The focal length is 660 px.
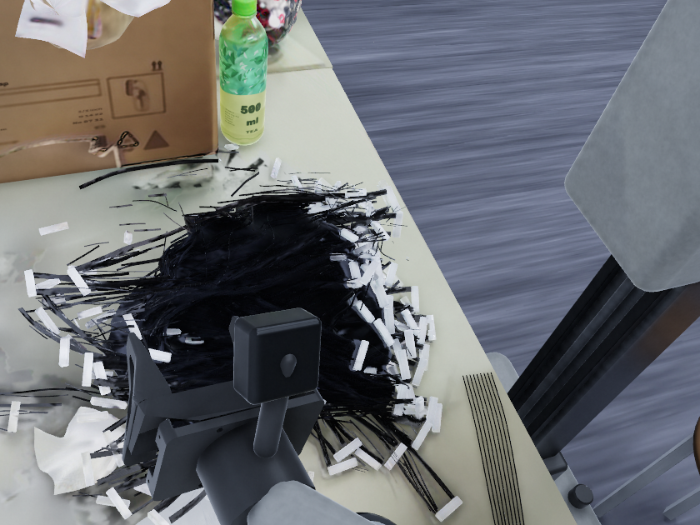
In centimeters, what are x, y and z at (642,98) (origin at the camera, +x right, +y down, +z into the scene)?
(26.9, -15.1, 61.6)

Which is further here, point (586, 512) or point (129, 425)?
point (586, 512)

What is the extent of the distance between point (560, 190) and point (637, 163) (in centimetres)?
156.8

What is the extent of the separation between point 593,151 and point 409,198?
4.339ft

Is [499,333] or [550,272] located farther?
[550,272]

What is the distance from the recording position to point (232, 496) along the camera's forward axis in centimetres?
35.0

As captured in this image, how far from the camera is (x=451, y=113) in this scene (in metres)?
2.31

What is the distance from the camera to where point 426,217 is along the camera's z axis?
1.97 metres

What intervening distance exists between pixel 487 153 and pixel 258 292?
1686 mm

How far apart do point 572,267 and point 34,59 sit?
5.222 ft

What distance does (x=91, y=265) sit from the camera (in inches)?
24.64

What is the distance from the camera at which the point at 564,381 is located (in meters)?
1.00

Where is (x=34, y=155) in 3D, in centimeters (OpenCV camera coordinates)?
(-39.0, -13.2, 80.5)

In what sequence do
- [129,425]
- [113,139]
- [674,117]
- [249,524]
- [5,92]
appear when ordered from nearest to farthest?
[249,524]
[129,425]
[674,117]
[5,92]
[113,139]

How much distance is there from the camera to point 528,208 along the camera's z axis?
6.764 ft

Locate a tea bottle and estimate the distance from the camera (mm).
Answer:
(245, 88), 859 mm

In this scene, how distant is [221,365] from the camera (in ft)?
2.08

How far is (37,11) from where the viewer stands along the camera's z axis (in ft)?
1.45
